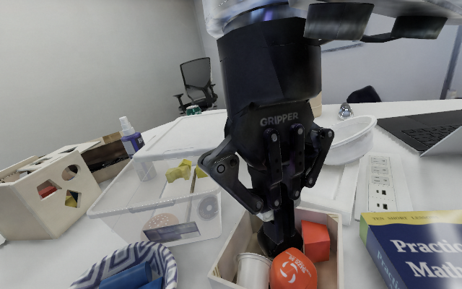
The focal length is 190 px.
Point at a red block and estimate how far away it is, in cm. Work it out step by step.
Location: (315, 236)
Endpoints: (303, 241), (329, 239)
Size in the image = √((329 − 303)² + (241 − 239)²) = 26 px
True size ≈ 3.3 cm
Depth = focal length × true size ÷ size in the image = 190 × 3.3 ÷ 26 = 24.1 cm
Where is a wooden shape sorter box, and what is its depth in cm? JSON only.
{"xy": [34, 221], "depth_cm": 38.1}
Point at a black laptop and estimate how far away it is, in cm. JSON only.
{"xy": [439, 125], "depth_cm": 50.4}
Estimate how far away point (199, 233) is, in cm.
31.0
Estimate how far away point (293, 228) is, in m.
0.176
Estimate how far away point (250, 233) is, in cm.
30.7
